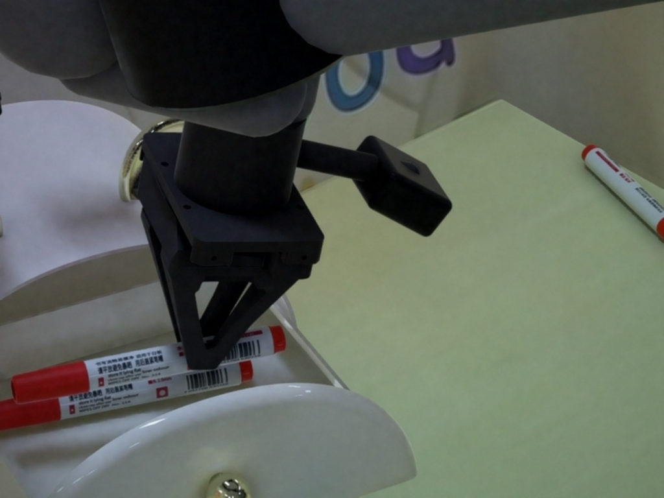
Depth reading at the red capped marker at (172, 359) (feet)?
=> 4.3 ft
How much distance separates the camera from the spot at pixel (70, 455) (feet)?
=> 4.3 ft
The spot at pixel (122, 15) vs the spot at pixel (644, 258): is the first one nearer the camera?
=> yes
